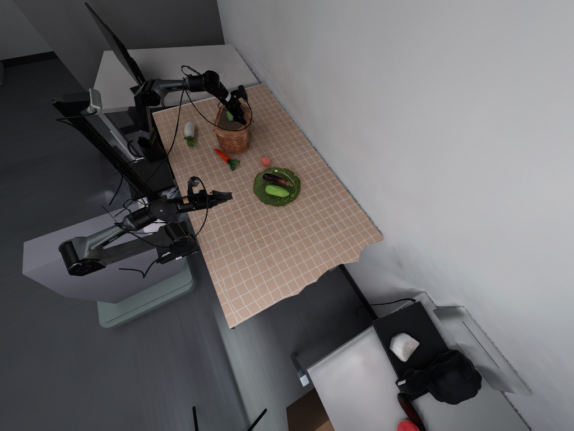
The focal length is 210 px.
proximity winner point (x=358, y=317) vs the screen located at (x=124, y=54) = The screen located at (x=124, y=54).
camera distance difference the black cap located at (x=456, y=379) vs point (x=550, y=137) = 0.235 meters.
depth to point (x=69, y=284) = 1.041 meters.
nearer to lens (point (x=314, y=318) / point (x=389, y=8)) = Point (x=389, y=8).
depth reading for point (x=395, y=218) = 0.922 meters.
estimated depth of point (x=164, y=249) = 0.938 meters.
